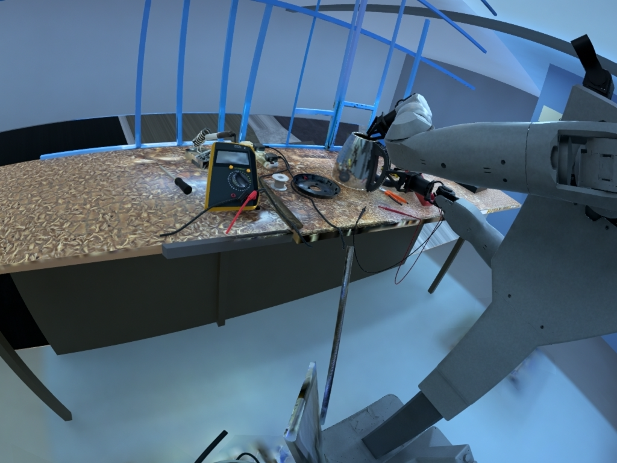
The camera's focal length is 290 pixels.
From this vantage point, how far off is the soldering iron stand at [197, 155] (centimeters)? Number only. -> 95.2
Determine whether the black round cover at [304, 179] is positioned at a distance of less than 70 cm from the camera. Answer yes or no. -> no
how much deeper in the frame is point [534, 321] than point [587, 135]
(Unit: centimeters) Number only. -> 22.2
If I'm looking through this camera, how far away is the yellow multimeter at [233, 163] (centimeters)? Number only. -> 73.9
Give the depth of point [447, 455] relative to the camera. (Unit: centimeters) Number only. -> 70.4
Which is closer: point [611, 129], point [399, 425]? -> point [611, 129]
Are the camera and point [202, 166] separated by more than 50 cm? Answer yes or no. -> yes
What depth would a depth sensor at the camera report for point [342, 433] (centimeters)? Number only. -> 107.1
